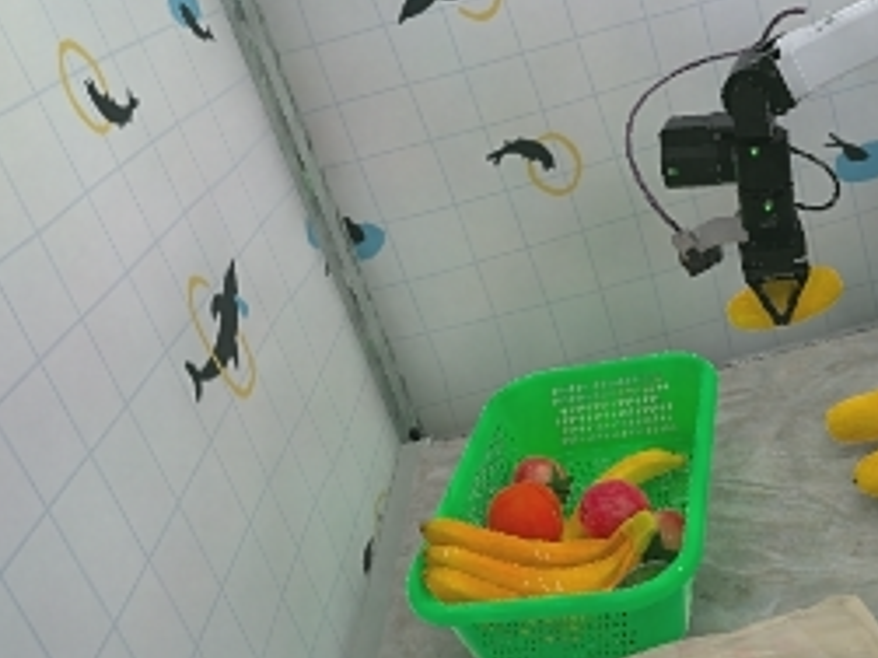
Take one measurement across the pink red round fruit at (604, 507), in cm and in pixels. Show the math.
Actual size ≈ 6.3 cm
Opposite edges: (581, 525), (634, 486)
Size in the image = √((634 − 581)² + (525 − 486)²) = 66 px
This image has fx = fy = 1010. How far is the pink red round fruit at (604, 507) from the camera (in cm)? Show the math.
Distance from the camera = focal length × actual size ÷ size in the image = 1010 × 6.3 ÷ 66 = 96.4 cm
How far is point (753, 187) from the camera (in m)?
1.004
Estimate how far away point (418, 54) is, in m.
1.199
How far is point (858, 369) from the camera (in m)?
1.173
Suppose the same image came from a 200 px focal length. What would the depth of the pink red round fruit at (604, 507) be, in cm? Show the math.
Distance from the camera = focal length × actual size ÷ size in the image = 200 × 6.3 ÷ 66 = 19.1 cm
